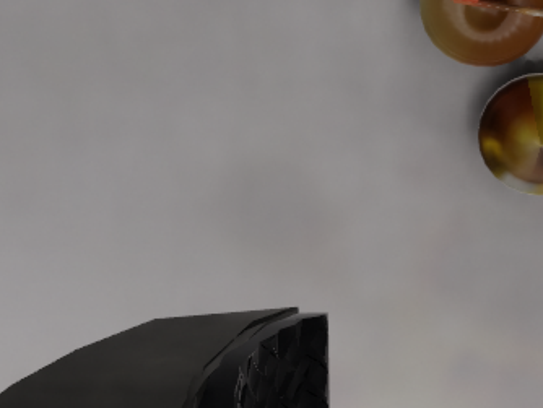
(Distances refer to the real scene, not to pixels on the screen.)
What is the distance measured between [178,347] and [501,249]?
135 millimetres

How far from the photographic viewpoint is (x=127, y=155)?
229 mm

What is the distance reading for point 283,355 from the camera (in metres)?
0.108

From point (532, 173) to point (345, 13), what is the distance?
3.8 centimetres

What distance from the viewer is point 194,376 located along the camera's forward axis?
0.099 meters

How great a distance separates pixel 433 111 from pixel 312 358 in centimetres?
11.5

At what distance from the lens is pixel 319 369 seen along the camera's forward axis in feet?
0.371

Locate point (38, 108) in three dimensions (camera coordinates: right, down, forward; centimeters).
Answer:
(-3.7, -1.5, 22.6)

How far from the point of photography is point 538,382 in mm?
242

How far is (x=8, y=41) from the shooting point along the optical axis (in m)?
0.222

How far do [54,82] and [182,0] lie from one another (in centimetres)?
2.5

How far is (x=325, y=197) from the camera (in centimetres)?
22.9

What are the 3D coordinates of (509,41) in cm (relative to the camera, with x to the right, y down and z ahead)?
(3.5, -2.4, 20.6)

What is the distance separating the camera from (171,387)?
3.86 inches
